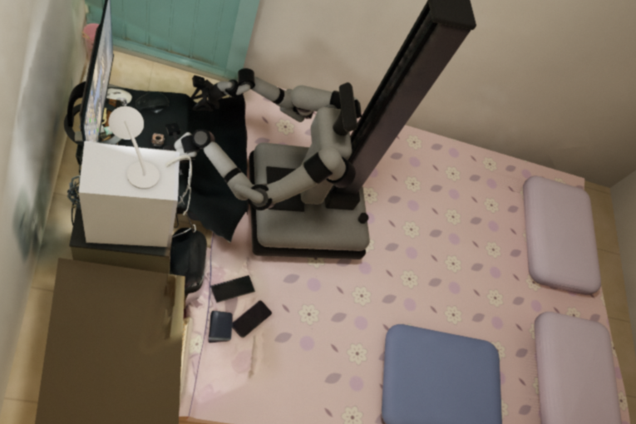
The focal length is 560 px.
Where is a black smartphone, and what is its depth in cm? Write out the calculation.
Location: (253, 313)
Edges: (236, 331), (266, 306)
Apparent span = sqrt((266 - 236)^2 + (331 - 306)^2) = 39 px
Actual span: about 16.2 cm
Depth = focal length * actual span / apparent span = 560 * 16.2 / 39 = 232.6 cm
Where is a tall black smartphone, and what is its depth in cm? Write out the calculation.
Location: (229, 288)
Edges: (213, 294), (251, 283)
Apparent span = sqrt((251 - 213)^2 + (294 - 283)^2) = 40 px
Actual span: about 16.2 cm
Depth = focal length * actual span / apparent span = 560 * 16.2 / 40 = 226.8 cm
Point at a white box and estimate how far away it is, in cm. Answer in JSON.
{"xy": [152, 217], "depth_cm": 176.0}
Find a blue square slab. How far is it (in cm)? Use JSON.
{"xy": [441, 389], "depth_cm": 230.8}
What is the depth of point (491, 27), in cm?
239.7
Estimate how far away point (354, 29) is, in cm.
246.7
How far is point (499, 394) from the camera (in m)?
2.399
